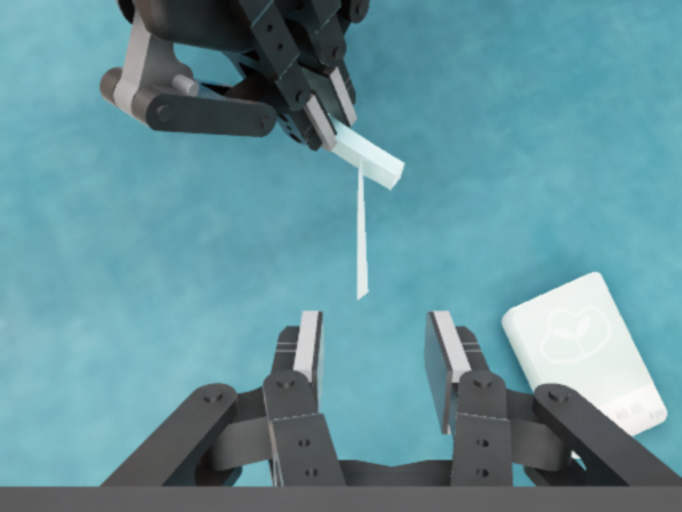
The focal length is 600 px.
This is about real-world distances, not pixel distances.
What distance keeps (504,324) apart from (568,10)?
198 millimetres

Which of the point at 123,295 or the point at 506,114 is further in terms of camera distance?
the point at 506,114

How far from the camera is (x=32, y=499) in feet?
0.12

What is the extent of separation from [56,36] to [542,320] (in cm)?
32.3

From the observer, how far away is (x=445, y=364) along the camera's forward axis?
16.9cm

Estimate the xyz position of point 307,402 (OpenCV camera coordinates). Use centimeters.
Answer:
(-0.9, 3.7, 15.2)

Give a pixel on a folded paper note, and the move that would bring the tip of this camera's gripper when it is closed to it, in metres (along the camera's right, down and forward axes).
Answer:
(361, 256), offset (-0.002, -0.029, 0.063)

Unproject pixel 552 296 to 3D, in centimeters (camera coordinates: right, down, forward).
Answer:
(10.9, 2.1, 31.2)

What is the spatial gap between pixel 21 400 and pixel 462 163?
0.27 metres

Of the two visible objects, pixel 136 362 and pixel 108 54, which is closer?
pixel 136 362

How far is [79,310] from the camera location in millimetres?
329

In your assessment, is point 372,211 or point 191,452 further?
point 372,211

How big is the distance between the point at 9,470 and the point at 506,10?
0.38 m

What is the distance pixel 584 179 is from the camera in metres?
0.34

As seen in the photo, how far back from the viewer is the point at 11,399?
31.9cm

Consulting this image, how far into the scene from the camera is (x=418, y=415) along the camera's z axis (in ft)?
1.04

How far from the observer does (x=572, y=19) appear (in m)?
0.37

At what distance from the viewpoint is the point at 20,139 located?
1.144 feet
